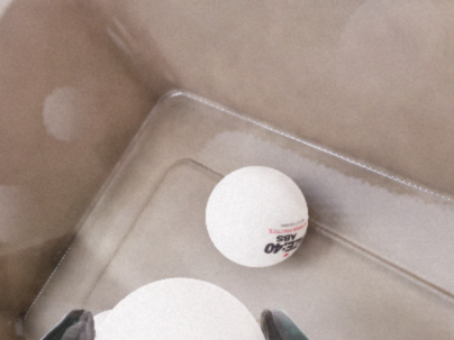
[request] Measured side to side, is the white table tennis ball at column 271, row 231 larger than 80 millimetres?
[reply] No
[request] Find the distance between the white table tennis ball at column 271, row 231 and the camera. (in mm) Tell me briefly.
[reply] Estimated at 142 millimetres.
